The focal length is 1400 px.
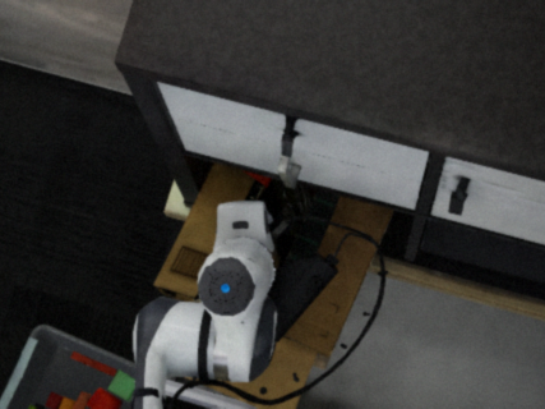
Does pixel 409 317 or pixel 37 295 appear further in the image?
pixel 37 295

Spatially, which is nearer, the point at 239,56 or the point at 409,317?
the point at 239,56

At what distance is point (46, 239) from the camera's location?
3.213 m

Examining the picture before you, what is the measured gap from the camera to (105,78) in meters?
3.293

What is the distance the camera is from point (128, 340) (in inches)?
124.08

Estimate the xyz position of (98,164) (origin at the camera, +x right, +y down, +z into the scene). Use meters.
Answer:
(-0.402, -0.093, 3.248)

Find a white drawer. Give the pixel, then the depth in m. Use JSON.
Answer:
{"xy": [268, 152], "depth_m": 1.833}

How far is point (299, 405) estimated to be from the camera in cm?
241.1

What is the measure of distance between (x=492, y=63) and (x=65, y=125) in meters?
1.850

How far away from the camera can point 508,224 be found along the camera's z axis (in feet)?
6.043

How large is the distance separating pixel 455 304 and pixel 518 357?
14.0 cm

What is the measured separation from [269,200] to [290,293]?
0.418 metres

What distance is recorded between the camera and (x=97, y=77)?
329.5 centimetres

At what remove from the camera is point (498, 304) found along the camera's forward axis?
2282 millimetres

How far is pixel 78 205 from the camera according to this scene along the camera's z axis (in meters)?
3.228

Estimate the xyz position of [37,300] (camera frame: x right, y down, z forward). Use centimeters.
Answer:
(-53.3, 21.9, 318.2)

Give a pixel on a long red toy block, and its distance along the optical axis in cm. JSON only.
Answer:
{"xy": [101, 368], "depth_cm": 312.1}

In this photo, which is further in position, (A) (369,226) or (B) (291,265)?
(A) (369,226)

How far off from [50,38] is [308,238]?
1.473 meters
